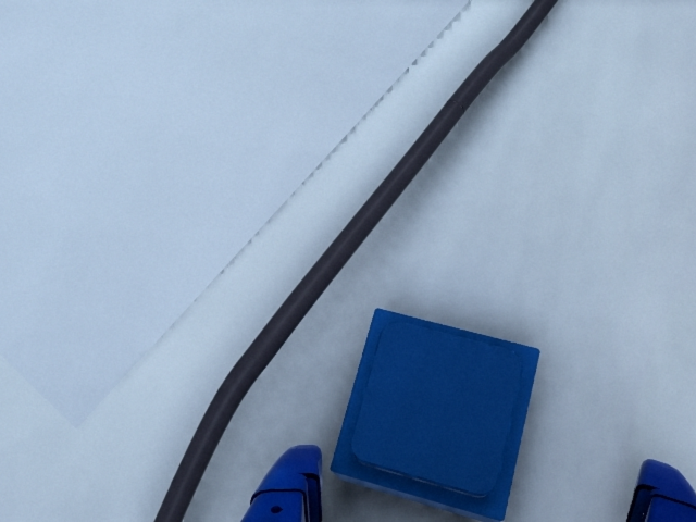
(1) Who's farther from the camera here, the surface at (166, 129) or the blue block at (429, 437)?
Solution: surface at (166, 129)
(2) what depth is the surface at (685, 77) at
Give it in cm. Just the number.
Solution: 18.7
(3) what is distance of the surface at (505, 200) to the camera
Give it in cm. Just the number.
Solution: 18.0
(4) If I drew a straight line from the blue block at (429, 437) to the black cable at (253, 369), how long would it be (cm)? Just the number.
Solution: 3.3
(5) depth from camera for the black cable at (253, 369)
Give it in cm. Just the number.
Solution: 13.8
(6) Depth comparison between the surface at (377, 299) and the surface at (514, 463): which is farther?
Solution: surface at (377, 299)
